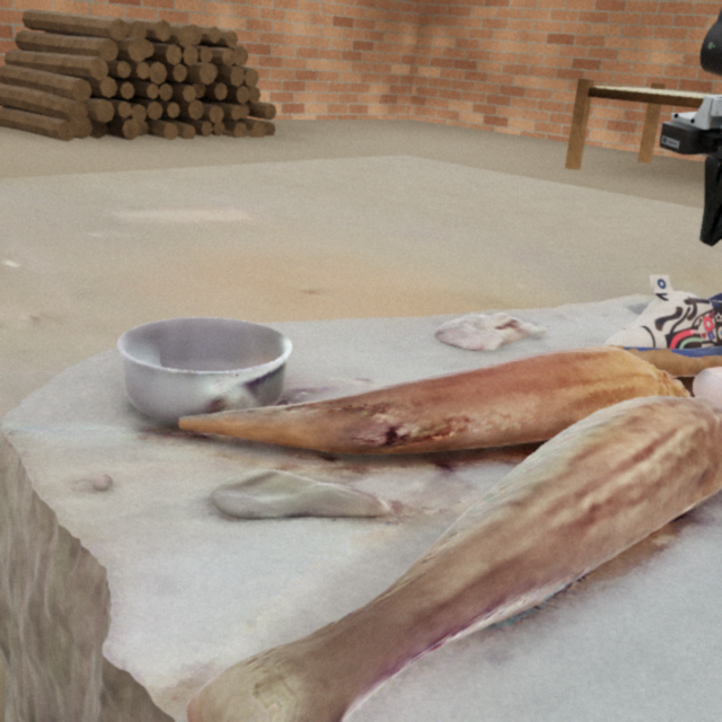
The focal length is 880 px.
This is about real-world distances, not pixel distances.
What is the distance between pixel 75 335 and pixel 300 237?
1.100 meters

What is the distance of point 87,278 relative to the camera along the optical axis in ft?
6.998

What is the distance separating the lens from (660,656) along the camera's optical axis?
1.507 ft

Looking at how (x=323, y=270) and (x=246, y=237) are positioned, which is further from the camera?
(x=246, y=237)

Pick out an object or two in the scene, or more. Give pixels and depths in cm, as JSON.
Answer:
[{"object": "small metal bowl", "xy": [246, 376], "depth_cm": 67.1}]

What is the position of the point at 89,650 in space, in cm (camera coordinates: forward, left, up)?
(50.2, 15.4, -16.4)

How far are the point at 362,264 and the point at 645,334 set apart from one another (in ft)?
5.516

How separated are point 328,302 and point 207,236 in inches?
28.32

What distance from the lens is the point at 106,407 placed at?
70.3 cm

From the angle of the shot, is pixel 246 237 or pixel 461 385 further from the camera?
pixel 246 237

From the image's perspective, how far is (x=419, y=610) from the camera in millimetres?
401

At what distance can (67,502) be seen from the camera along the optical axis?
1.834ft

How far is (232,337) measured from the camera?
785 millimetres

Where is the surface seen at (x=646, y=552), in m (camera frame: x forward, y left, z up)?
(0.557, -0.180, -0.120)

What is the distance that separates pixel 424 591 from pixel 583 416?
0.305 meters

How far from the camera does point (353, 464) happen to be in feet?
2.106

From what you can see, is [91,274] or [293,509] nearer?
[293,509]

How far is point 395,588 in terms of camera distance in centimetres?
41.3
